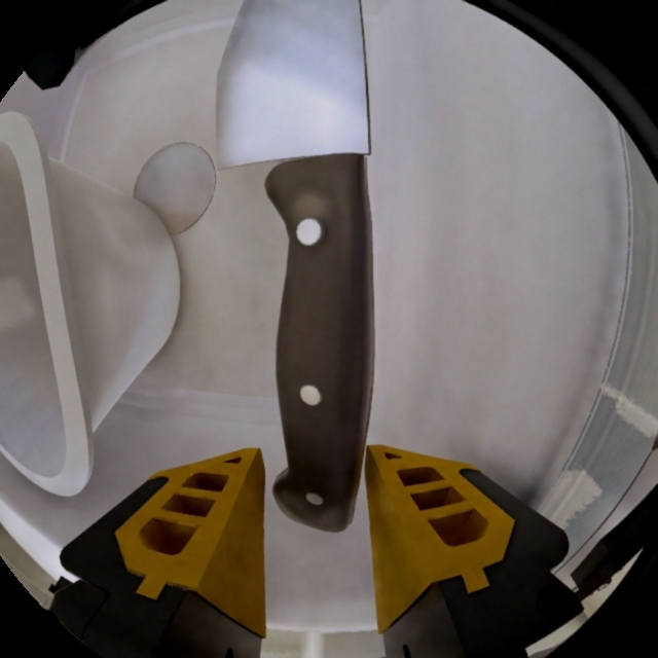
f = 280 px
Which object lies further away from the lens, the spot at pixel x=344, y=375 or the spot at pixel x=161, y=290?
[1] the spot at pixel x=161, y=290
[2] the spot at pixel x=344, y=375
1
Please verify whether the lens is less than 48 millimetres from the spot at pixel x=270, y=541.
[1] No
[2] Yes
1
In this picture, how far from the camera is the spot at pixel x=414, y=259?
[1] 468 millimetres
[2] 75 millimetres
[3] 138 millimetres
[4] 254 millimetres
3
How far back from the lens is the spot at pixel x=429, y=301?
[1] 58 millimetres
[2] 120 millimetres
2
What's the range from the camera to the spot at pixel x=503, y=116?
[1] 38 millimetres
[2] 54 millimetres
2
How far is the spot at pixel x=507, y=454 from me, looking through this camera?
[1] 7 millimetres
[2] 14 millimetres
[3] 29 millimetres
[4] 59 millimetres
4
